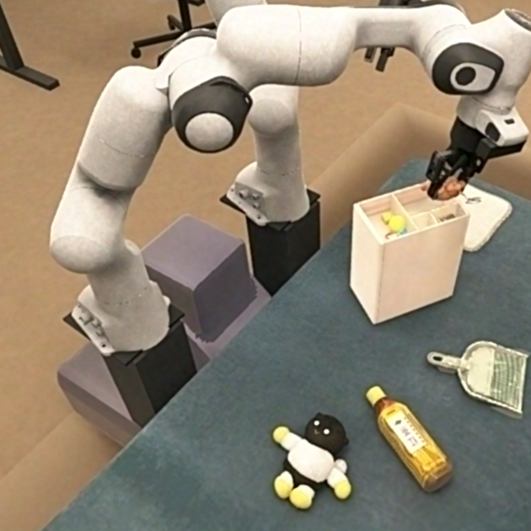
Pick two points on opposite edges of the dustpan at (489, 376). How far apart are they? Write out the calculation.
True size ≈ 18.9 cm
Opposite edges: (431, 364), (523, 384)
Size in the image = sqrt((523 - 431)^2 + (384 - 364)^2) = 94 px
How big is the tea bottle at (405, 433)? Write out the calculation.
True size ≈ 19.3 cm
Opposite edges: (379, 399), (443, 484)
Size in the image = sqrt((443 - 379)^2 + (484 - 399)^2) = 106 px
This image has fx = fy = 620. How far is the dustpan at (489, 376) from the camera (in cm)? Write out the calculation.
Distance from the camera = focal length * true size / size in the image = 620 * 18.9 / 94 = 124.7 cm
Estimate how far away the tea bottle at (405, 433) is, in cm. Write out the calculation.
Distance from the camera = focal length * true size / size in the image = 620 * 19.3 / 106 = 112.9 cm
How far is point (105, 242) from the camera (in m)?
1.033
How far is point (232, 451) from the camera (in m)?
1.167
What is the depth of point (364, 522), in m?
1.080
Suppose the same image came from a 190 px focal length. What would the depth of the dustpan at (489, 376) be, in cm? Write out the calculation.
Distance from the camera = focal length * true size / size in the image = 190 * 18.9 / 94 = 38.2 cm
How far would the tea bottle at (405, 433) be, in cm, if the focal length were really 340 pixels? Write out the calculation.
Distance from the camera = focal length * true size / size in the image = 340 * 19.3 / 106 = 61.9 cm
